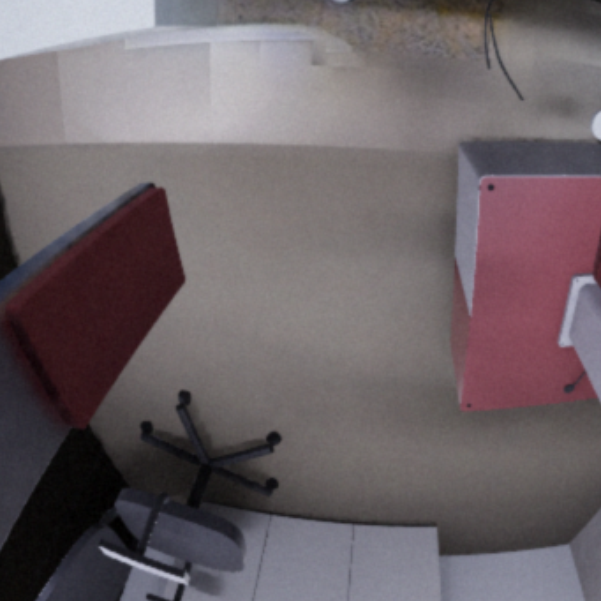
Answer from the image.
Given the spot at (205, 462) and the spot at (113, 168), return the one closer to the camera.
The nearer to the camera, of the spot at (205, 462) and the spot at (113, 168), is the spot at (113, 168).

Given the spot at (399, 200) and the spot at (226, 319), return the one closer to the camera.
The nearer to the camera, of the spot at (399, 200) and the spot at (226, 319), is the spot at (399, 200).

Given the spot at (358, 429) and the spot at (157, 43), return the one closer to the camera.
The nearer to the camera, of the spot at (358, 429) and the spot at (157, 43), is the spot at (157, 43).

